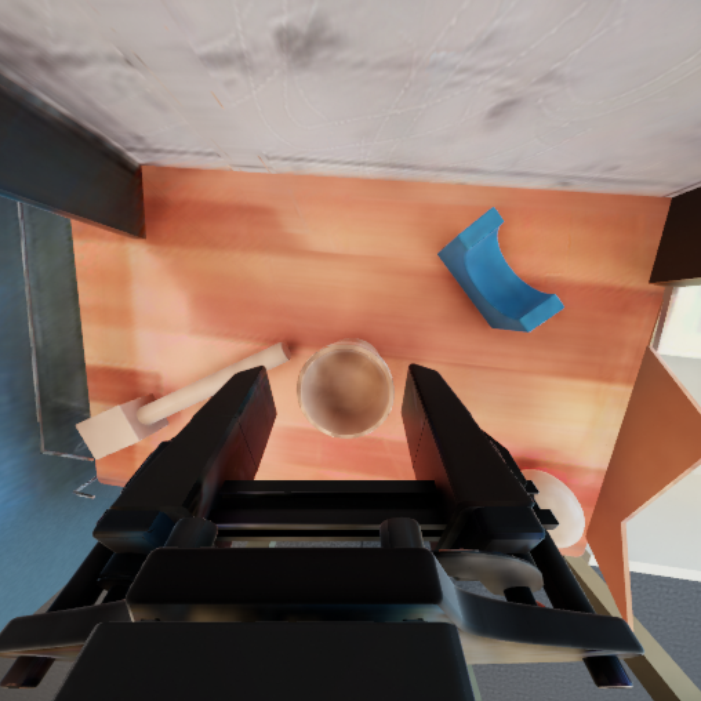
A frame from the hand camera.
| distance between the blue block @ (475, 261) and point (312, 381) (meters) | 0.11 |
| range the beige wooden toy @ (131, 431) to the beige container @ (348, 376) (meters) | 0.14 |
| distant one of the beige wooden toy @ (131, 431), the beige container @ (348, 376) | beige wooden toy |
